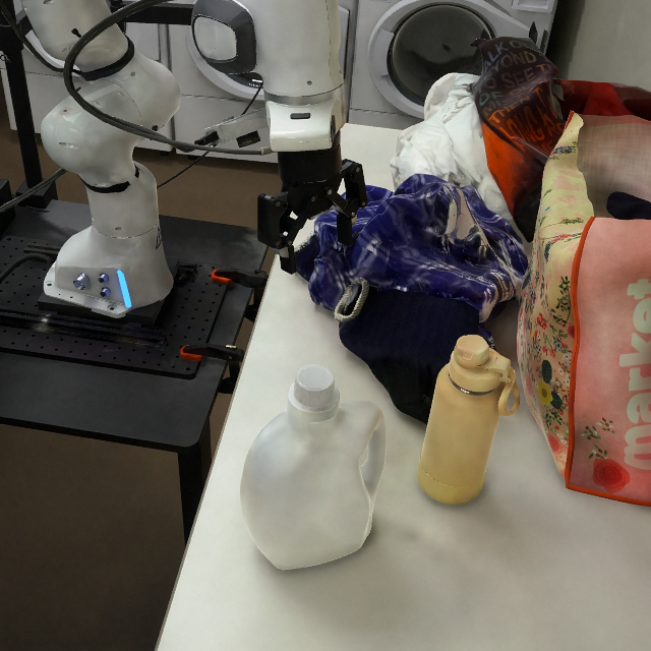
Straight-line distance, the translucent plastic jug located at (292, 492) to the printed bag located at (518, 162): 83 cm.
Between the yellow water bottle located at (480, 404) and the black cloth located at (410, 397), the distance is 25 cm.
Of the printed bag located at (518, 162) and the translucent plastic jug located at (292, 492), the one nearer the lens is the translucent plastic jug.
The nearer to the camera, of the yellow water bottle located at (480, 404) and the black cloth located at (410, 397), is the yellow water bottle.
